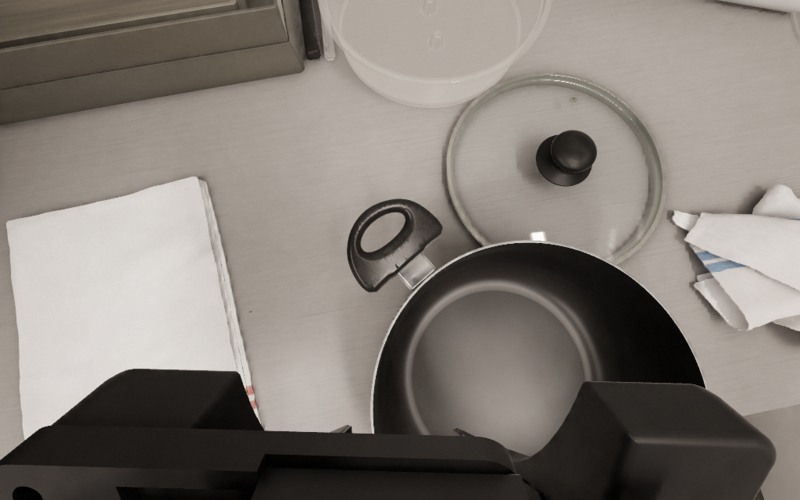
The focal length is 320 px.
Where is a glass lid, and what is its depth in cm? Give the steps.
Position in the image: (602, 195)
Edge pixels: (447, 149), (666, 179)
Size in pixels = √((666 − 447)² + (179 − 149)²) = 221 px
Real size ≈ 24.5 cm
Depth = focal length × real size / size in pixels = 320 × 24.5 / 221 = 35.5 cm
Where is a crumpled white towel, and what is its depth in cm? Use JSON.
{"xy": [751, 299], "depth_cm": 31.4}
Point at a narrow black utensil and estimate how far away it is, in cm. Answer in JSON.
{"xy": [311, 51], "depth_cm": 38.7}
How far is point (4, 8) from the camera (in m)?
0.35
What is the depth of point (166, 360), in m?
0.32
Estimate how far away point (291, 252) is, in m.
0.36
